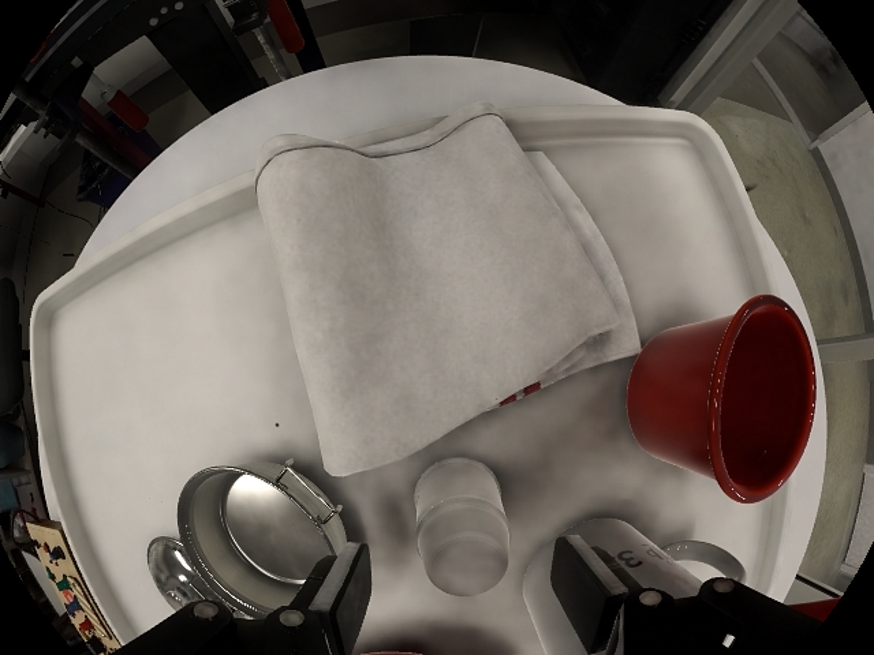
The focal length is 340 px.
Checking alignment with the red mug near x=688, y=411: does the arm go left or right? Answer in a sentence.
To grasp the red mug near x=688, y=411, the jaws have to slide right.

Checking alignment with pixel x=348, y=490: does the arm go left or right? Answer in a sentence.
To grasp pixel x=348, y=490, the jaws have to slide left.

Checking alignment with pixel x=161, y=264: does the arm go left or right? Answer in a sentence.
To grasp pixel x=161, y=264, the jaws have to slide left.

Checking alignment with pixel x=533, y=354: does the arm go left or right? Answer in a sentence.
To grasp pixel x=533, y=354, the jaws have to slide right.

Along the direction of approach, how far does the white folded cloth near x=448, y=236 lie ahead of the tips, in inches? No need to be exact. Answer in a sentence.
The along-axis distance from the fingertips to the white folded cloth near x=448, y=236 works out to 2 in.

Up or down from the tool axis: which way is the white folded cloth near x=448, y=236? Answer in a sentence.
For pointing at the white folded cloth near x=448, y=236, the required vertical shift in the tool frame is up.

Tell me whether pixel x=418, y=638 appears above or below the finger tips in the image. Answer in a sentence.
Pixel x=418, y=638 appears below the finger tips in the image.

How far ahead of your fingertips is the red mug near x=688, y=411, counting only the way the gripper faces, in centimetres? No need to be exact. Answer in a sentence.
The fingertips would draw level with the red mug near x=688, y=411 after a forward move of 1 cm.

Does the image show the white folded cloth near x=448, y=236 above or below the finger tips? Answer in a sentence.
The white folded cloth near x=448, y=236 appears above the finger tips in the image.

